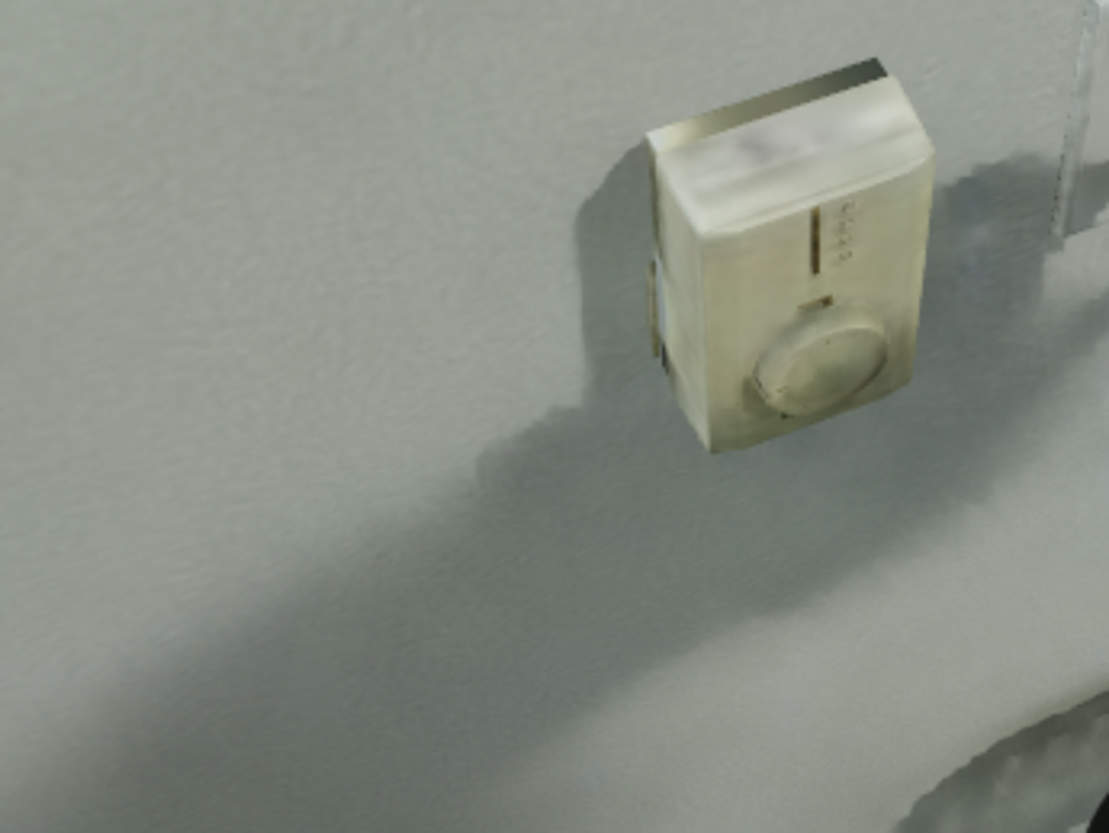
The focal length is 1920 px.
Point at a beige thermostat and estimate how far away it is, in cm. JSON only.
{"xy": [744, 178], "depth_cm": 51.9}
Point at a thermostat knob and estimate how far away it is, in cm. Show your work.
Pixel: (834, 339)
Opposite edges: (759, 392), (883, 329)
Size in the image = sqrt((883 - 759)**2 + (392 - 329)**2) = 139 px
True size ~ 4.0 cm
Depth = focal length * true size / size in the image = 1920 * 4.0 / 139 = 55.3 cm
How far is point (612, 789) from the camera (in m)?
0.87
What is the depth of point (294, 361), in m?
0.55
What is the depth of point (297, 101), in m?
0.48
